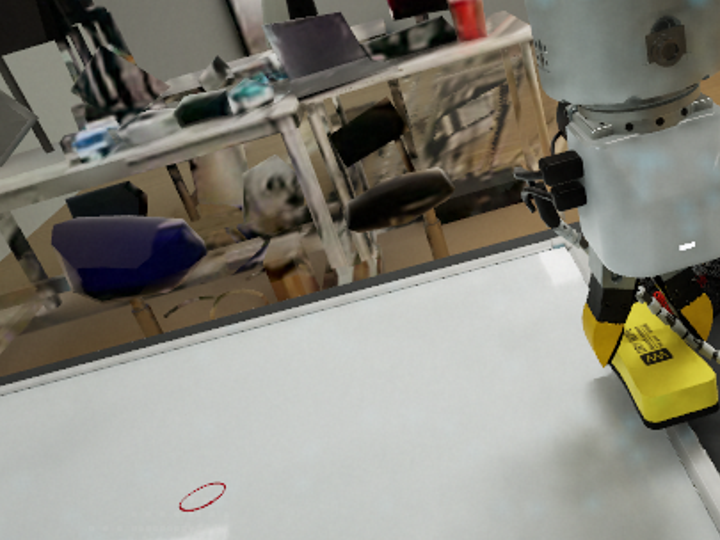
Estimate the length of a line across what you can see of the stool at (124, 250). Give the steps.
True span: about 39.2 cm
Opposite edges: (72, 218), (179, 285)
Span in the image = sqrt((179 - 72)^2 + (285 - 218)^2) = 126 px
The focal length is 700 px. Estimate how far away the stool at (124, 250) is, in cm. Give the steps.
Distance = focal length * true span / span in the image = 700 * 39.2 / 126 = 217.8 cm
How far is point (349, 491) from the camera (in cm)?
51.6
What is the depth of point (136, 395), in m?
0.72
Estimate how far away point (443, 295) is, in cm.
74.2
